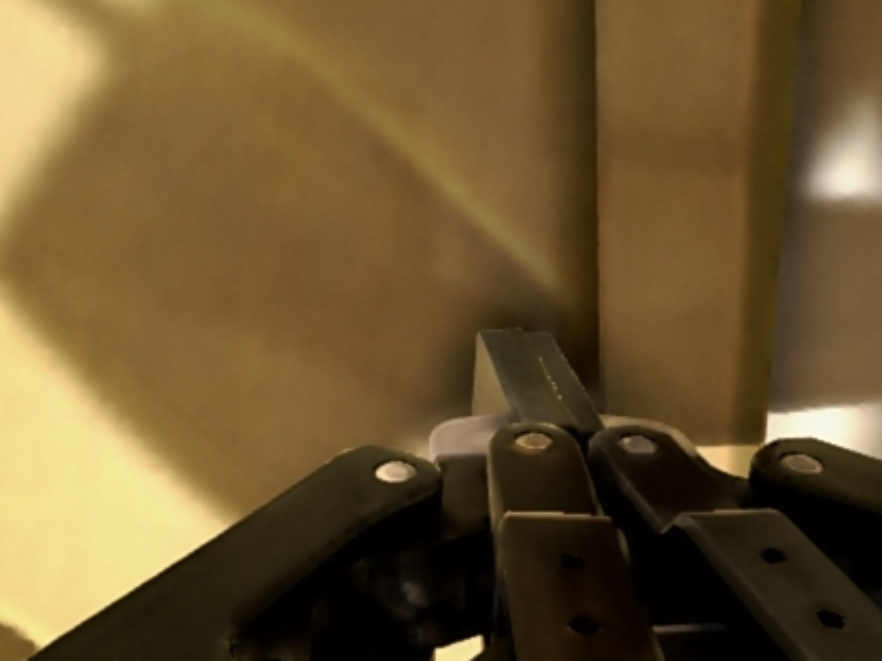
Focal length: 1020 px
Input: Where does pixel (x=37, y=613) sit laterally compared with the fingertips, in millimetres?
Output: 90 mm left.
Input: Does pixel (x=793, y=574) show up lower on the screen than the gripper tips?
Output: Yes.
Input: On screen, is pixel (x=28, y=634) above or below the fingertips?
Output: Below.
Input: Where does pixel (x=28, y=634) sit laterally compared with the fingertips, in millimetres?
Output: 93 mm left.
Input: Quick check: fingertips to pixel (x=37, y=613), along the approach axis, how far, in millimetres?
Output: 25 mm.
